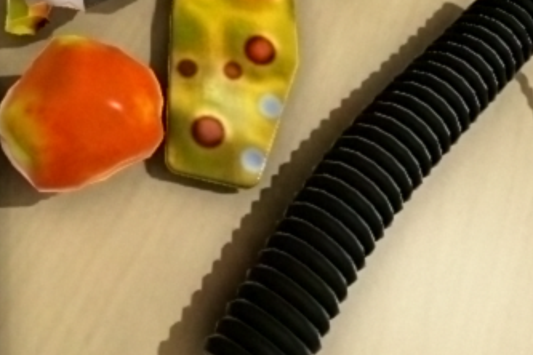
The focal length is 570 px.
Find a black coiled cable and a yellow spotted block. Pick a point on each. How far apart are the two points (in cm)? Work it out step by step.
Black coiled cable: pixel (480, 51), depth ≈ 17.3 cm
Yellow spotted block: pixel (234, 104), depth ≈ 16.3 cm
Difference in the image plane ≈ 7.7 cm
Depth difference = 17.3 - 16.3 = 1.0 cm
Total distance = √(difference in the image plane² + depth difference²) = √(7.7² + 1.0²) = 7.8 cm
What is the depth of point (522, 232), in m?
0.18
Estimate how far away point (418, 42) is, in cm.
19.5
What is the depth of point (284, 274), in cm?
14.1
